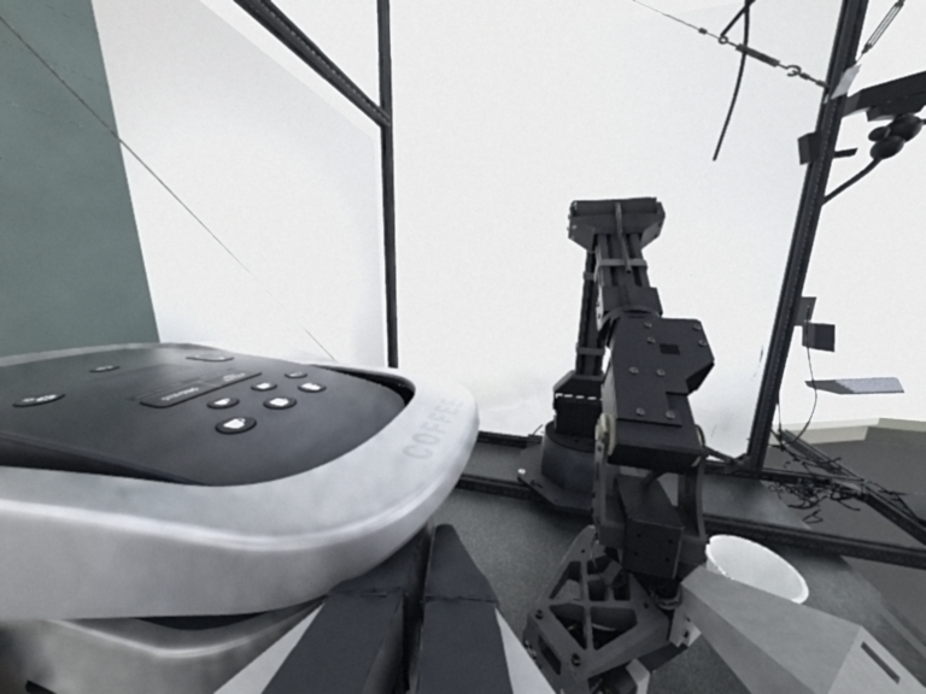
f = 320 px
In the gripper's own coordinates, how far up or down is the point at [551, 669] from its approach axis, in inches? Down 6.7 inches
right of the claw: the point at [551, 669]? Yes
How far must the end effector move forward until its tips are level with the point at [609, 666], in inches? Around 2.2 inches
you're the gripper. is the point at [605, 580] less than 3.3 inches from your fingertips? No
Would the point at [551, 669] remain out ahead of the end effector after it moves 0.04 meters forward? Yes
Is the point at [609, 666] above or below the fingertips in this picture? Below
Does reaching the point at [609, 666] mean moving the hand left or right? Right
